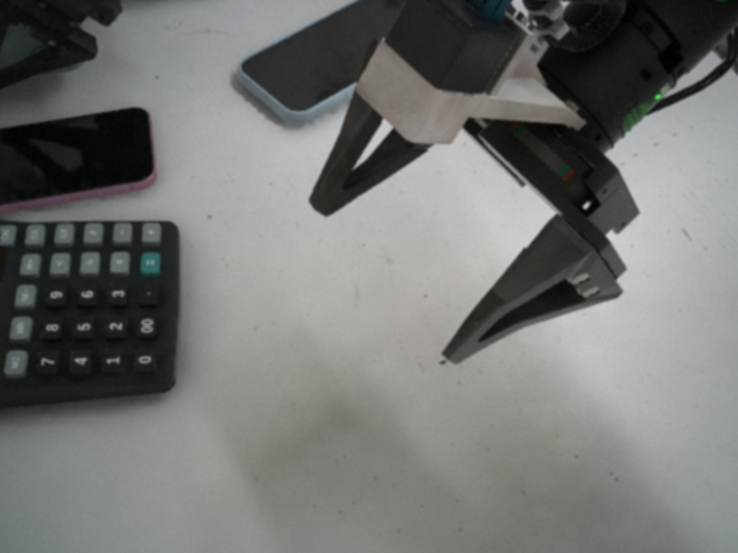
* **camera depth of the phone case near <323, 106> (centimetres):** 64.1
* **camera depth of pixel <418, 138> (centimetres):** 32.6
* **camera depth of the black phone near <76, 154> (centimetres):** 62.2
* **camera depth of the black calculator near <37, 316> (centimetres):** 52.7
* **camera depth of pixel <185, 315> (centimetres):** 55.0
